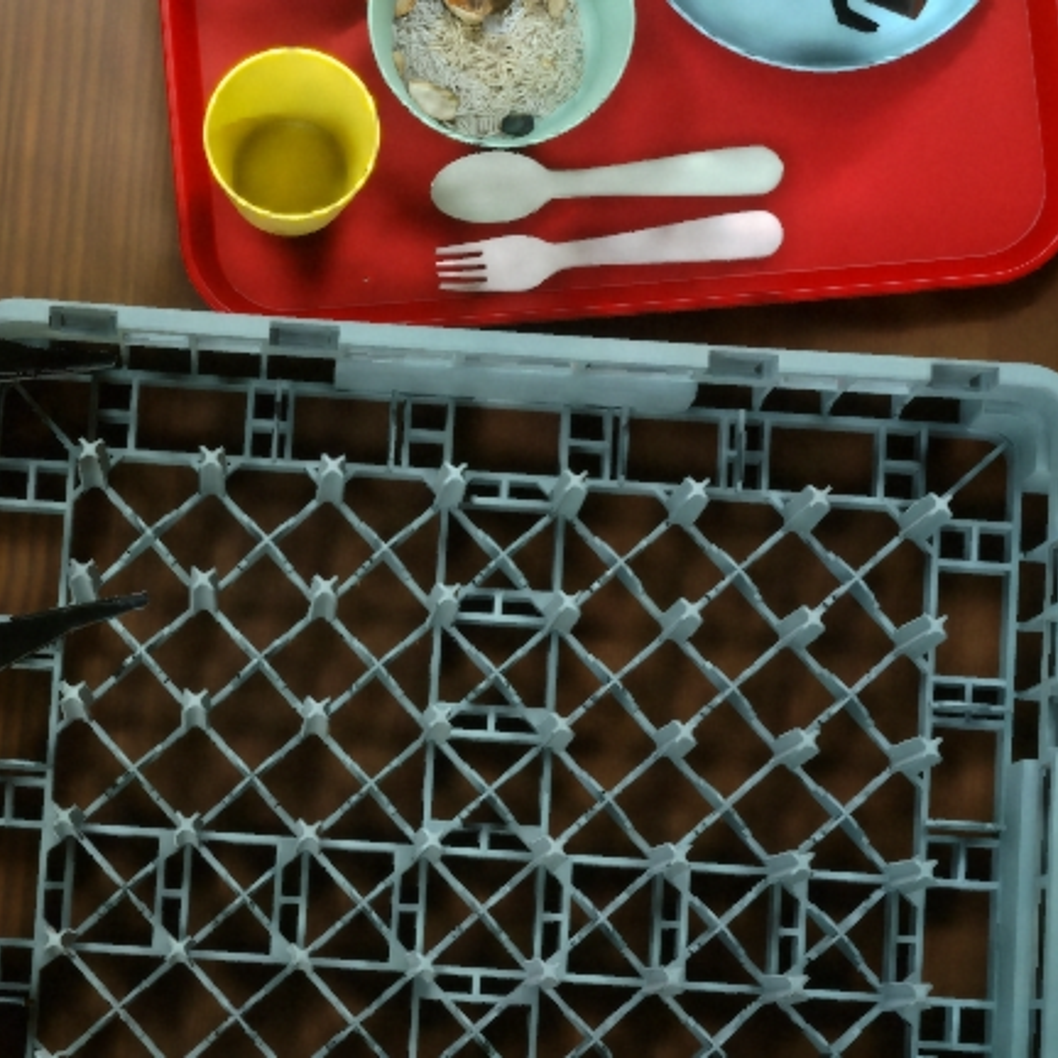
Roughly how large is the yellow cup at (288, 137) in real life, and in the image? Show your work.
Physical size ≈ 7.8 cm
Edges: (229, 198), (353, 73)
Size in the image = √((353 − 229)² + (198 − 73)²) = 176 px
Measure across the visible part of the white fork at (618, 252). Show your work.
Physical size ≈ 13.5 cm
Edges: (487, 266), (783, 235)
Size in the image = √((783 − 487)² + (266 − 235)²) = 298 px
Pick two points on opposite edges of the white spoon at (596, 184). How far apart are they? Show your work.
Physical size ≈ 15.8 cm
Edges: (431, 188), (778, 181)
Size in the image = √((778 − 431)² + (188 − 181)²) = 347 px
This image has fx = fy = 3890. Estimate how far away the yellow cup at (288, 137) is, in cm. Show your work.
Depth = focal length × physical size / size in the image = 3890 × 7.8 / 176 = 172.4 cm
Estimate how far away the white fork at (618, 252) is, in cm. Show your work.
Depth = focal length × physical size / size in the image = 3890 × 13.5 / 298 = 176.2 cm
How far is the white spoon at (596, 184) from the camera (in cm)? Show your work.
Depth = focal length × physical size / size in the image = 3890 × 15.8 / 347 = 177.1 cm
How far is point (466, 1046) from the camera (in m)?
1.73
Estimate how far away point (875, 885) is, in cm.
174.0
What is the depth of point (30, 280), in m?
1.77
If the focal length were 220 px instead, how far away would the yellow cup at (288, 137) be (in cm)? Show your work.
Depth = focal length × physical size / size in the image = 220 × 7.8 / 176 = 9.8 cm
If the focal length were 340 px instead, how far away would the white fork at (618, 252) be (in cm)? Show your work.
Depth = focal length × physical size / size in the image = 340 × 13.5 / 298 = 15.4 cm
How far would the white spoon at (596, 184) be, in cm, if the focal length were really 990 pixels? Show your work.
Depth = focal length × physical size / size in the image = 990 × 15.8 / 347 = 45.1 cm
